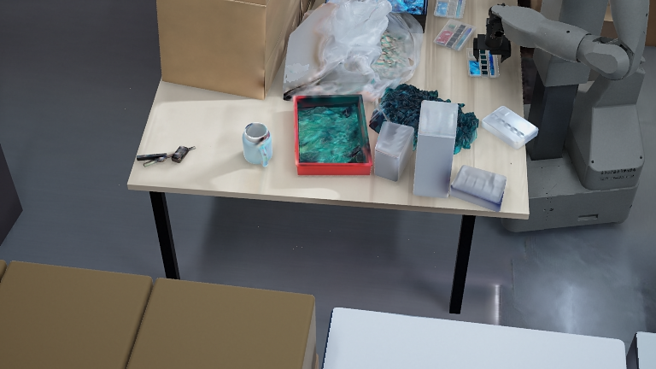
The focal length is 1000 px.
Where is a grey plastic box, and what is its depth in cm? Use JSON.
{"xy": [399, 145], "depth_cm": 303.2}
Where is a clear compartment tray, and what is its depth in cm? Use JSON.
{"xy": [495, 72], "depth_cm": 340.5}
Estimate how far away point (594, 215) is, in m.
3.797
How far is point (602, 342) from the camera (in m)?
2.041
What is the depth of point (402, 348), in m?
2.031
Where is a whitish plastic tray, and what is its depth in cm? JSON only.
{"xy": [494, 123], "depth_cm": 321.1}
